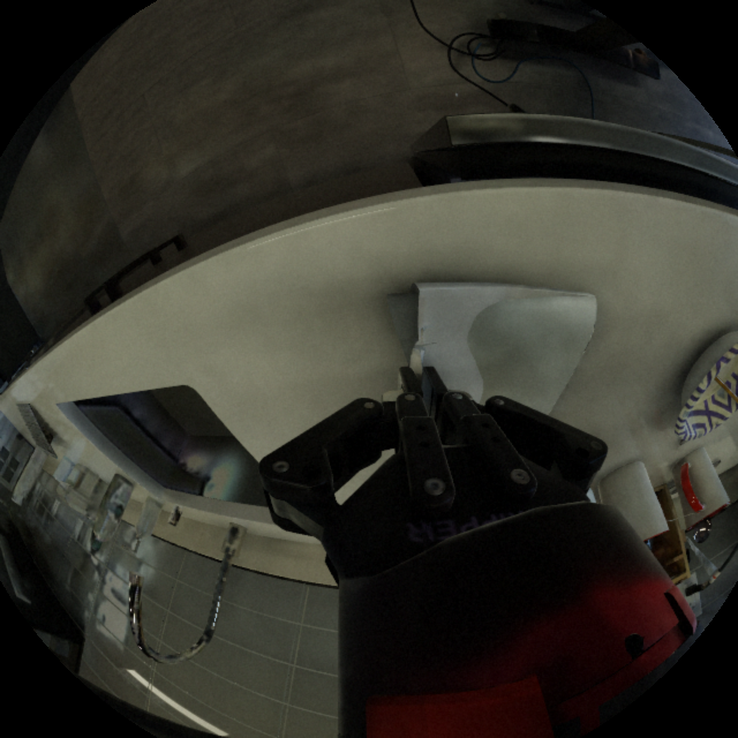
Is it the case that the point at 656,405 is closer to the camera than the point at 482,309?
Answer:
No.
Are the camera and the point at 295,413 more than 200 mm apart?
Answer:
Yes.
which is deeper the point at 566,474 or the point at 457,84
Use a full sentence.
Answer:
Of the point at 566,474 and the point at 457,84, the camera is farther from the point at 457,84.
Estimate the distance between the camera and the point at 548,474. Use a full sentence.
Answer:
Seen from the camera, the point at 548,474 lies at a depth of 80 mm.
Estimate how far from the lens the point at 424,513 is. Use a full sentence.
Answer:
The camera sees the point at 424,513 at a depth of 67 mm.
So how far is the point at 457,84 from the point at 566,474? Use a full sentence.
Answer:
From the point at 457,84 to the point at 566,474 it is 1028 mm.
